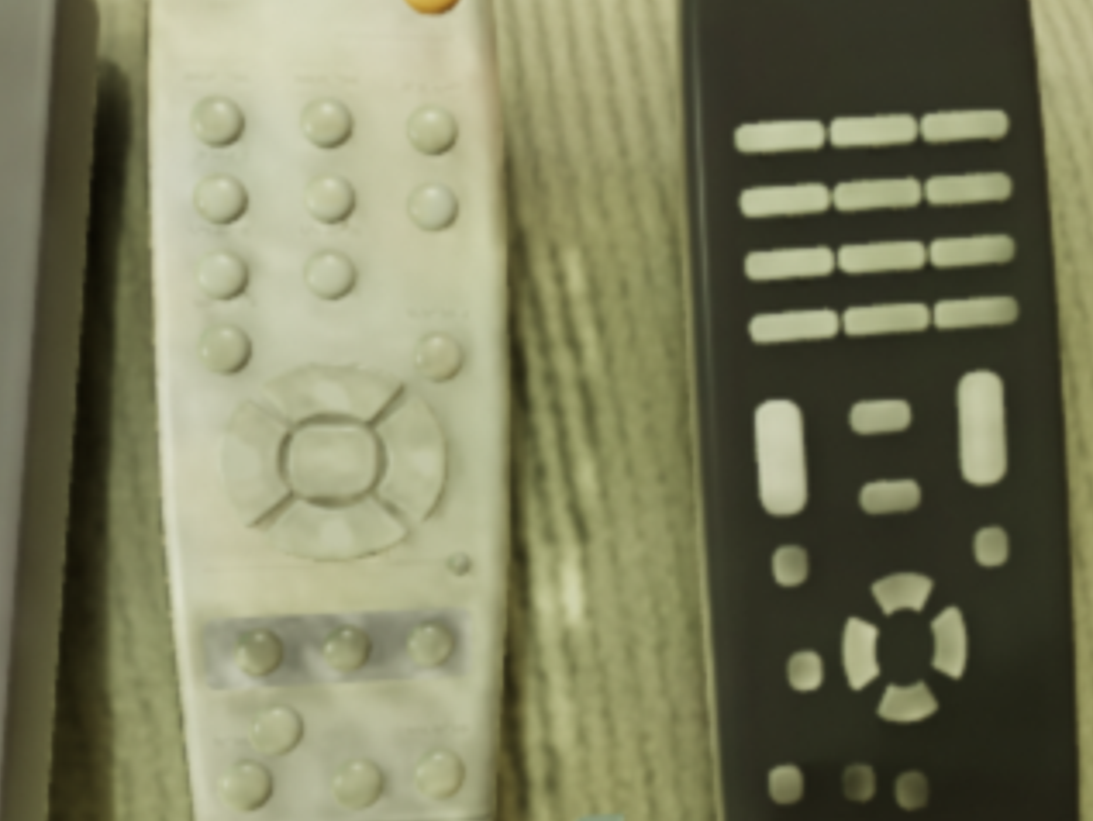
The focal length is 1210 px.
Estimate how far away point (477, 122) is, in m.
0.168
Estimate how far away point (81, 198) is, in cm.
17.4
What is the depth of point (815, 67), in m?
0.162
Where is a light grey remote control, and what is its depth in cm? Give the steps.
Position in the image: (377, 453)
Edge pixels: (155, 464), (509, 457)
Size in the image = √((509 - 155)² + (464 - 457)²) = 354 px
True size ≈ 4.7 cm
Depth = focal length × true size / size in the image = 1210 × 4.7 / 354 = 16.1 cm
